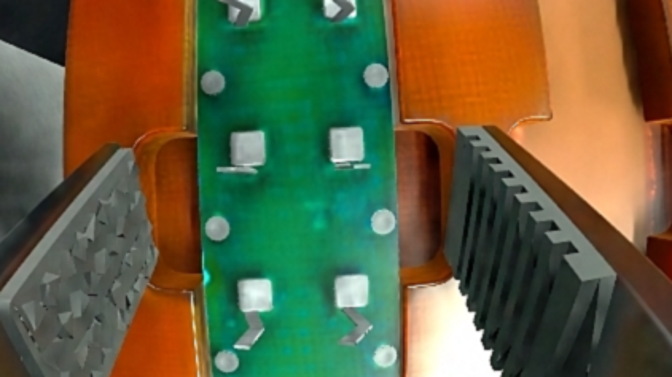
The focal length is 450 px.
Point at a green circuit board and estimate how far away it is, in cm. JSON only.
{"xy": [303, 85], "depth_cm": 10.0}
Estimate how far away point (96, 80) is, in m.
0.10
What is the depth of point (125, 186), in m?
0.06
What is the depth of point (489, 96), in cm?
9.8
